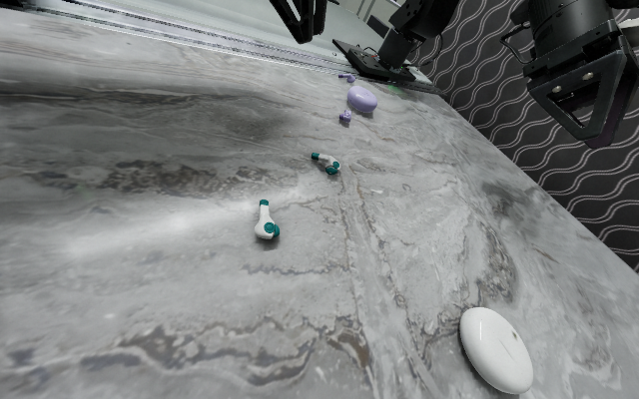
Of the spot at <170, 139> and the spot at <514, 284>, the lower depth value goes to the spot at <170, 139>.
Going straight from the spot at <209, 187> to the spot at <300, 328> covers 11 cm.
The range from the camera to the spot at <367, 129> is 28 cm.
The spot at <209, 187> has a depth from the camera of 14 cm.
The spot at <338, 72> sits 37 cm from the camera.
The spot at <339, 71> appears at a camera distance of 38 cm.
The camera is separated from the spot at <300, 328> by 11 cm.
